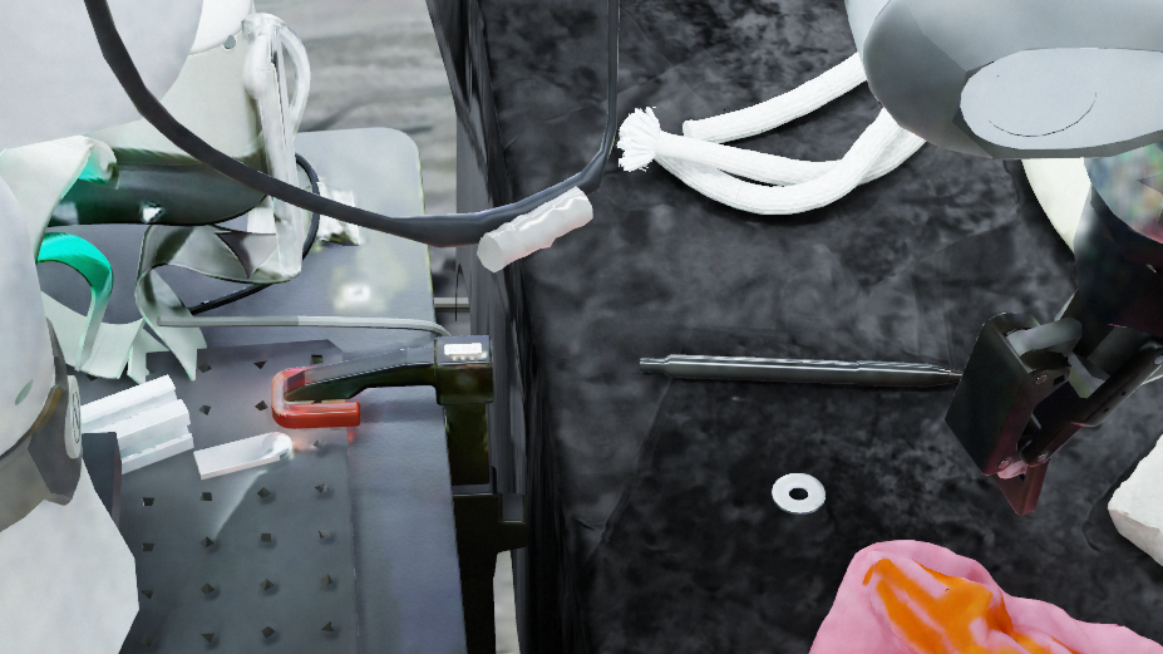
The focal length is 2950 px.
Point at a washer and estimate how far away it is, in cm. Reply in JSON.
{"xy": [799, 506], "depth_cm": 123.4}
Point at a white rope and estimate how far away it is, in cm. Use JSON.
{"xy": [649, 136], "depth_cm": 134.2}
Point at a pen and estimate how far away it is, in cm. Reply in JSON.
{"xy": [705, 365], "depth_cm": 127.9}
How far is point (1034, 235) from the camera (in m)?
1.34
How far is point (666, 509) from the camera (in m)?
1.24
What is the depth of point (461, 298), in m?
2.50
